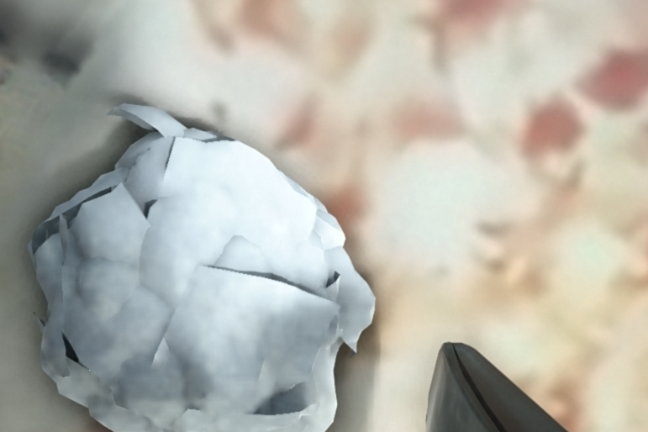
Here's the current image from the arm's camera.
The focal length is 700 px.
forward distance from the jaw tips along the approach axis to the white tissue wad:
0.5 cm.
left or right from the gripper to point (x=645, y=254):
Right.
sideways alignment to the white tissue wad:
Right: 0.4 cm.
